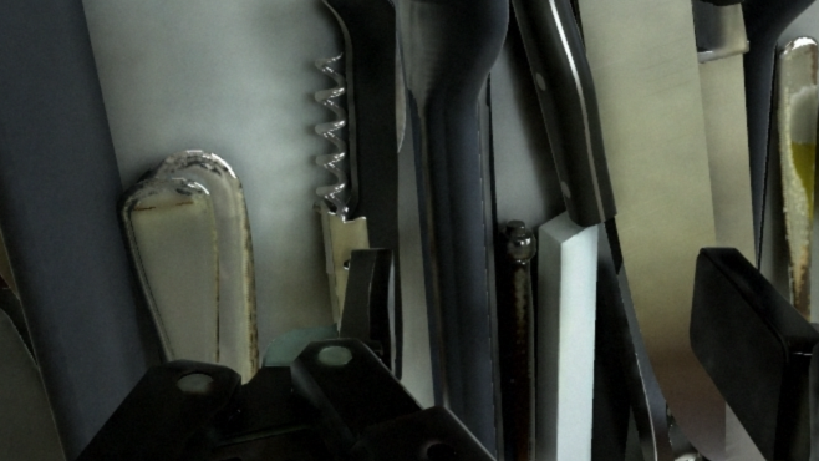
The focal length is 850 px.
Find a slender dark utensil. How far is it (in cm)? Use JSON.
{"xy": [520, 371], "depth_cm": 28.0}
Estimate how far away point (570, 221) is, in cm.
27.1
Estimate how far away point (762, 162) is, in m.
0.29
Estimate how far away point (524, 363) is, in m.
0.28
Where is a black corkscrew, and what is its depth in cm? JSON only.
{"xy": [369, 150], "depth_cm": 23.8}
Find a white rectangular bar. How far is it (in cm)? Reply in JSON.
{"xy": [573, 305], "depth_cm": 27.2}
